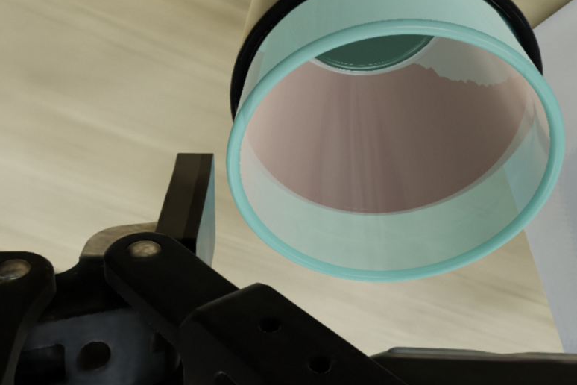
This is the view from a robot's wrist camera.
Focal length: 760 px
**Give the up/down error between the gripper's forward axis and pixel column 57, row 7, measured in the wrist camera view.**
1 mm up

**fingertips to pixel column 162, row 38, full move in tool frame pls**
81 mm left, 13 mm down, 167 mm forward

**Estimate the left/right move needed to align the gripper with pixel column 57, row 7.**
124 mm left

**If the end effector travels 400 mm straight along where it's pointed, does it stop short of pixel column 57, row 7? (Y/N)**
N

